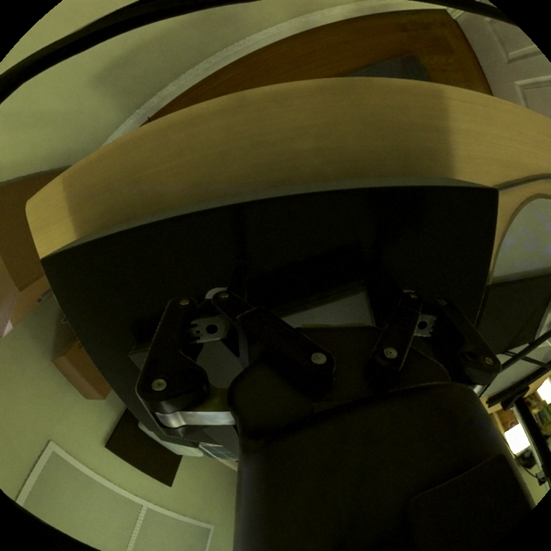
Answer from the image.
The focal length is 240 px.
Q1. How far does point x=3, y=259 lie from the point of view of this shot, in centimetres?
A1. 45.8

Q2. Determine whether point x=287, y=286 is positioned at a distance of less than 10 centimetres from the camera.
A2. no

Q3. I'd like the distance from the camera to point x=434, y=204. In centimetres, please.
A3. 13.4

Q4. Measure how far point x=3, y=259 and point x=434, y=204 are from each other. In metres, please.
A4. 1.135

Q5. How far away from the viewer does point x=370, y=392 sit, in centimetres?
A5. 6.6

